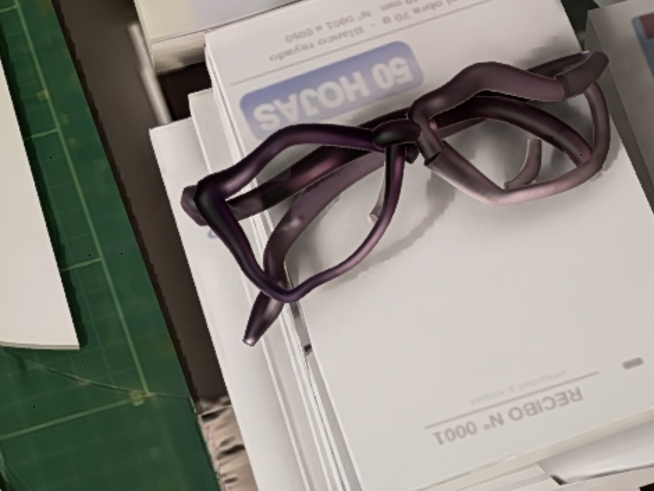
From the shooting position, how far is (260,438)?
0.954 m

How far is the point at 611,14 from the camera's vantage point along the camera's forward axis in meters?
0.986

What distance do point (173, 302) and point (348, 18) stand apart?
0.344ft

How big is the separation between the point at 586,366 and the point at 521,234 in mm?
47

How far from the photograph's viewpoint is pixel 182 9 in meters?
1.024

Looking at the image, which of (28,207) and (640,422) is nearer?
(640,422)

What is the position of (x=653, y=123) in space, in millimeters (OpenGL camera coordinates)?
(99, 37, -966)

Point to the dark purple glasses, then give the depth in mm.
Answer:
(533, 130), 929 mm

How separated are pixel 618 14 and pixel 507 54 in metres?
0.046

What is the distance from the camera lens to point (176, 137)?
1.006m

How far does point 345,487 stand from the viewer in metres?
0.910

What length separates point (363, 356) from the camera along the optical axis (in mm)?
911

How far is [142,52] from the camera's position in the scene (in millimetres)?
1037

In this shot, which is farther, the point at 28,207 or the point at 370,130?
the point at 28,207

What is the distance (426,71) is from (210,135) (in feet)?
0.255

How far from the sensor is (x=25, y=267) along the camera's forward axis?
0.991 meters

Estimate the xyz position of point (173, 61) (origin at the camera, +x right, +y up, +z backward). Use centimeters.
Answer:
(-5.0, 5.9, -103.0)
